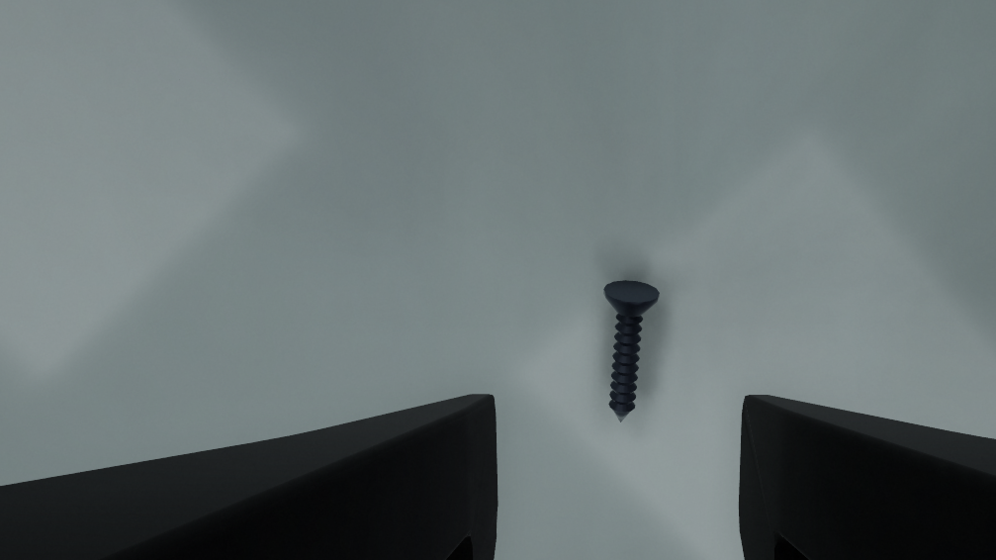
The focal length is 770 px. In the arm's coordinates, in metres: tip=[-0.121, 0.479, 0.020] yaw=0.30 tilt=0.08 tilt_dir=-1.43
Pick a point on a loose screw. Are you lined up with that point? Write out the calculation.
Loose screw: pixel (629, 302)
Going straight down, the gripper lands at: (615, 350)
Error right in the picture ≈ 0.001 m
Error up in the picture ≈ 0.008 m
Picture right, in the arm's axes = (cos(yaw), sin(yaw)) = (cos(0.30), sin(0.30)) = (0.955, 0.296)
Picture up, in the arm's axes = (-sin(yaw), cos(yaw)) = (-0.296, 0.955)
Move = error right × picture right + error up × picture up = 0.001 × (0.955, 0.296) + 0.008 × (-0.296, 0.955) = (-0.001, 0.008) m
Target = tip + move = (-0.121, 0.479) + (-0.001, 0.008) = (-0.122, 0.487) m
Length of the move = √((-0.001)² + 0.008²) = 0.008 m
Lined up (within 0.02 m)? 0.008 < 0.02, so yes
